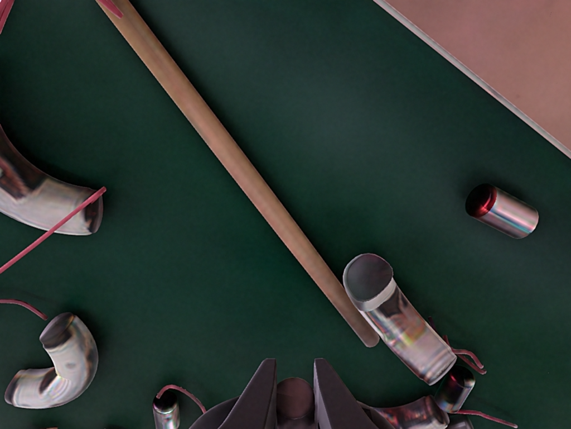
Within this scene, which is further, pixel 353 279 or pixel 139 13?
pixel 353 279

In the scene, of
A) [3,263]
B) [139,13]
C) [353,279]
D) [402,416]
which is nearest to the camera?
[139,13]

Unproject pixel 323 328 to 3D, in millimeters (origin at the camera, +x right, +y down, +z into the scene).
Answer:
(15, 45, 169)

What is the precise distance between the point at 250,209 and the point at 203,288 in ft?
0.129

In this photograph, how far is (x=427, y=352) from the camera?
144mm

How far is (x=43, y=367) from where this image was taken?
184mm

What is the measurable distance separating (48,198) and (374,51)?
0.316 ft

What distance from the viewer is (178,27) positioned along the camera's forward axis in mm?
105

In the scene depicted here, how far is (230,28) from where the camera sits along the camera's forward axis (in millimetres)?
106

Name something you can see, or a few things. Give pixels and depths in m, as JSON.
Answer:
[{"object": "long wooden stick", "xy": [259, 188], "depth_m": 0.125}, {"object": "white curved tube", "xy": [57, 205], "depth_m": 0.120}]

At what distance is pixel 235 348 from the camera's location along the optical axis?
0.578 ft

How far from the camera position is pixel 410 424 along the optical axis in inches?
7.36

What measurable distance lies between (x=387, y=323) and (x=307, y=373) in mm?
56

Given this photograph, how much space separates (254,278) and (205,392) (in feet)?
0.243

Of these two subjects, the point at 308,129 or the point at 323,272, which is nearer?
the point at 308,129

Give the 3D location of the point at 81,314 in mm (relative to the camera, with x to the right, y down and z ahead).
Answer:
(-78, 38, 165)

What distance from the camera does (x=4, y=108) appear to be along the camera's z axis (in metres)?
0.118

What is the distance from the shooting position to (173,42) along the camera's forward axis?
4.23 inches
